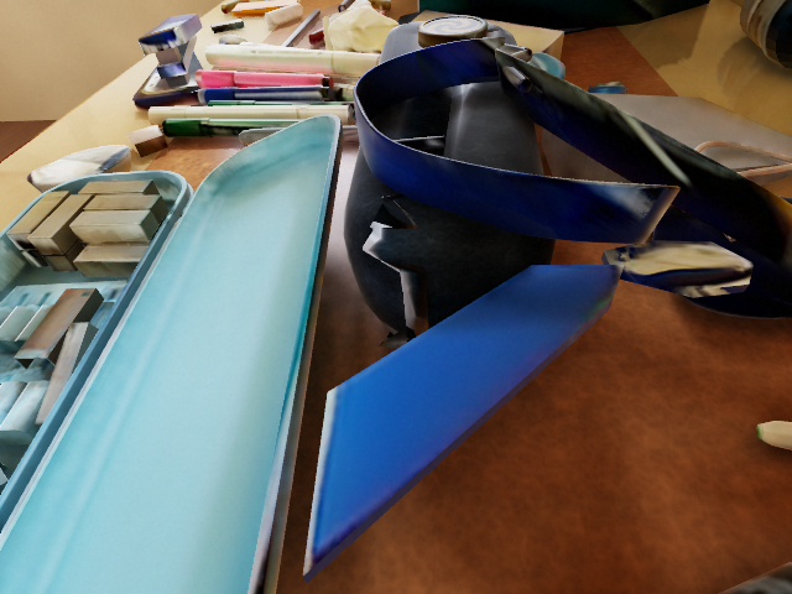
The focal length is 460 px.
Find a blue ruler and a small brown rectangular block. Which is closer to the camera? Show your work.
Blue ruler: pixel (499, 353), depth ≈ 10.0 cm
Small brown rectangular block: pixel (55, 323), depth ≈ 16.1 cm
Compare the depths: 10.0 < 16.1
Answer: blue ruler
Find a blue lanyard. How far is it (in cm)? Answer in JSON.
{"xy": [561, 206], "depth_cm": 10.9}
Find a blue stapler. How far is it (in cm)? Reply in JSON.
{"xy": [165, 36], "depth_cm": 32.4}
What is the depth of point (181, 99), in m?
0.336
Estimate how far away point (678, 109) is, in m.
0.259
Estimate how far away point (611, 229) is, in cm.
11.5
